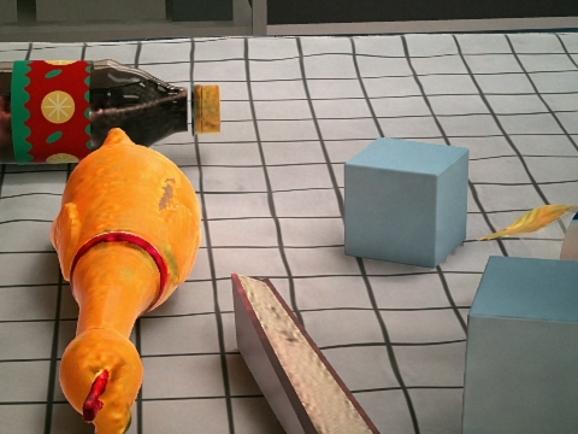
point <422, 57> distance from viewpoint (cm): 140
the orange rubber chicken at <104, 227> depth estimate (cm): 92
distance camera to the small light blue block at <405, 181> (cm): 99
